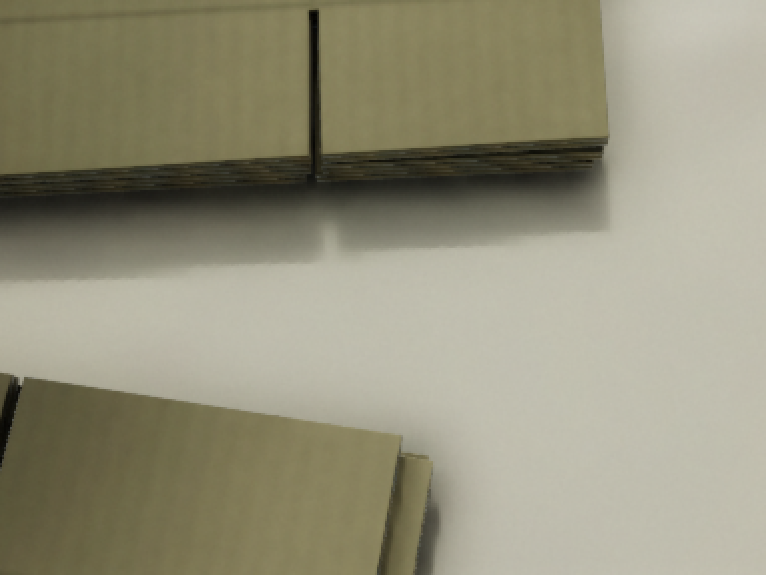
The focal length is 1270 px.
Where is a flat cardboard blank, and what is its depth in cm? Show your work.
Location: (529, 158)
Endpoints: (321, 165), (604, 152)
Size in pixels = sqrt((604 - 321)^2 + (165 - 152)^2) = 283 px
Actual size ≈ 7.6 cm
Distance = focal length * actual size / size in pixels = 1270 * 7.6 / 283 = 34.1 cm
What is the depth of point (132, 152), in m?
0.34
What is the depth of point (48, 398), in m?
0.32
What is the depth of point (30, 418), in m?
0.32
